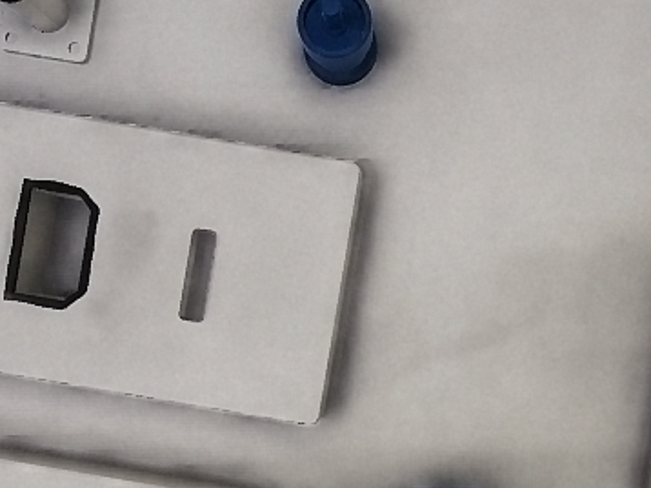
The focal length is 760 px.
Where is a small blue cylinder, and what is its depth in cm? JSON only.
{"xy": [339, 35], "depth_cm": 13.5}
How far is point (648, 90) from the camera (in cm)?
14.8
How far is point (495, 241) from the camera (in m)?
0.149
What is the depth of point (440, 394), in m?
0.149
